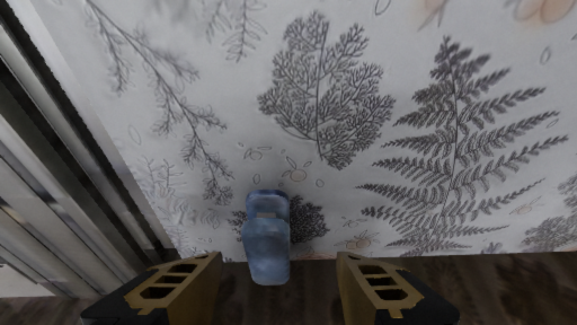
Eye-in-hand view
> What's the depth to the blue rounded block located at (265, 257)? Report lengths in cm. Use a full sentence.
The estimated depth of the blue rounded block located at (265, 257) from the camera is 15.2 centimetres.
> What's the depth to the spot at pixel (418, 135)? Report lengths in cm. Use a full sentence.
The estimated depth of the spot at pixel (418, 135) from the camera is 13.2 centimetres.
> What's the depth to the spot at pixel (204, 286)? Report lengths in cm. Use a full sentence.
The estimated depth of the spot at pixel (204, 286) from the camera is 12.3 centimetres.
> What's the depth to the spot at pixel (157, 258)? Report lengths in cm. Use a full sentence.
The estimated depth of the spot at pixel (157, 258) from the camera is 25.4 centimetres.
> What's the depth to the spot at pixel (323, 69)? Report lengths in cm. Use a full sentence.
The estimated depth of the spot at pixel (323, 69) from the camera is 11.0 centimetres.
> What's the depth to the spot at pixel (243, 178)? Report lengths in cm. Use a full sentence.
The estimated depth of the spot at pixel (243, 178) from the camera is 15.0 centimetres.
